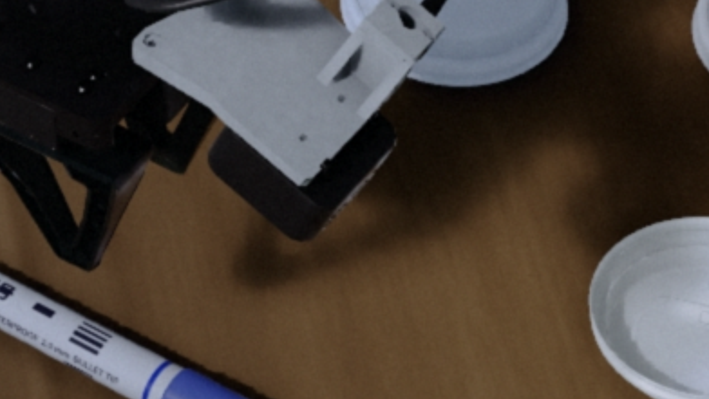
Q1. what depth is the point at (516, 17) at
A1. In camera coordinates, the point at (516, 17) has a depth of 1.66 m.

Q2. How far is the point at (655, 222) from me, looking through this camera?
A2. The point at (655, 222) appears at a camera distance of 1.62 m.

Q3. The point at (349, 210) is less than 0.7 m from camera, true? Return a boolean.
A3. false

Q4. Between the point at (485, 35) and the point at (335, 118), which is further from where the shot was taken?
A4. Of the point at (335, 118) and the point at (485, 35), the camera is farther from the point at (485, 35).

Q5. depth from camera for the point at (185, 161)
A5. The distance between the lens and the point at (185, 161) is 1.51 m.

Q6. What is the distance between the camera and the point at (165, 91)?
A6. The point at (165, 91) sits 1.42 m from the camera.

